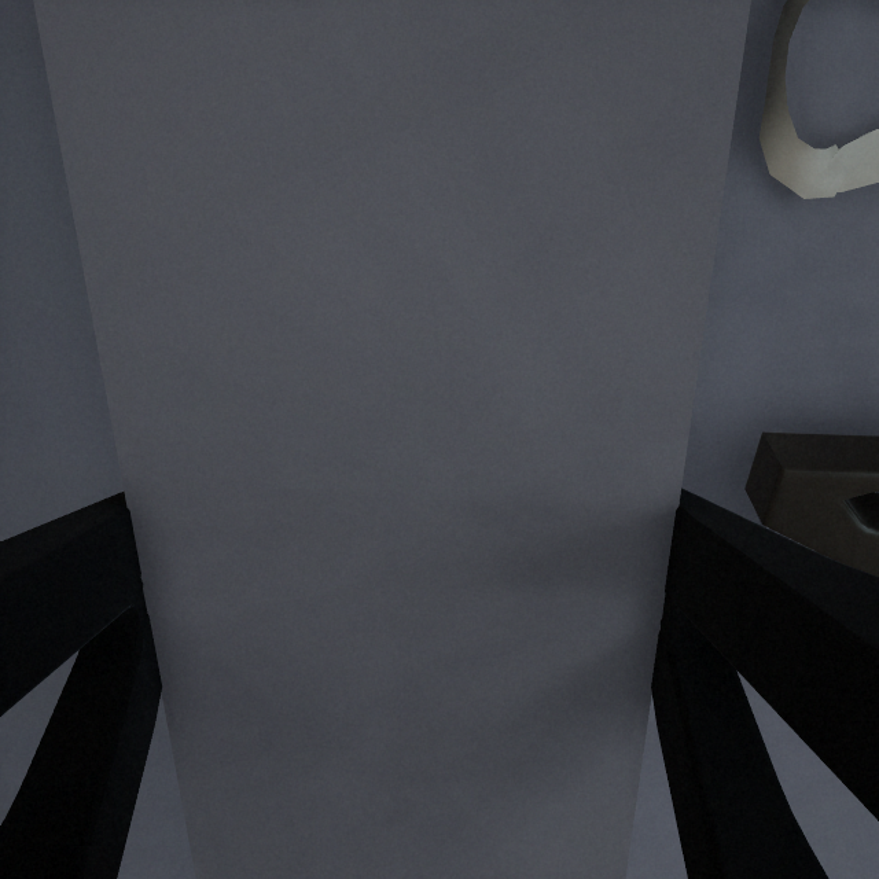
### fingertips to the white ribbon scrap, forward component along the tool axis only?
4.2 cm.

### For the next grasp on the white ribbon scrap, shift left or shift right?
Right.

